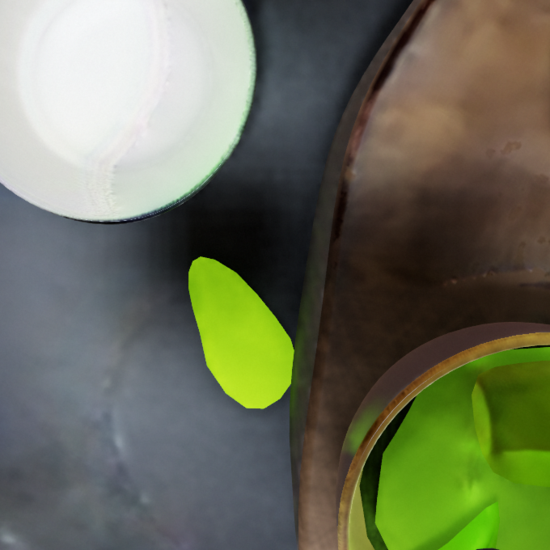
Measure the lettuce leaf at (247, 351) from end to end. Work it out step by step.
Real size ≈ 6.9 cm
Opposite edges: (190, 267), (280, 398)
Size in the image = √((280 − 190)² + (398 − 267)²) = 159 px
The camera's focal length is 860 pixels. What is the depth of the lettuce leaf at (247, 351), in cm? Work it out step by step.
Depth = focal length × real size ÷ size in the image = 860 × 6.9 ÷ 159 = 37.3 cm
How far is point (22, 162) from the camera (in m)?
0.34
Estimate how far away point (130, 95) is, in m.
0.36
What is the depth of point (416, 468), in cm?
25.6
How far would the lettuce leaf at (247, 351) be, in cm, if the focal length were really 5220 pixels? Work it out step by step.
Depth = focal length × real size ÷ size in the image = 5220 × 6.9 ÷ 159 = 226.5 cm
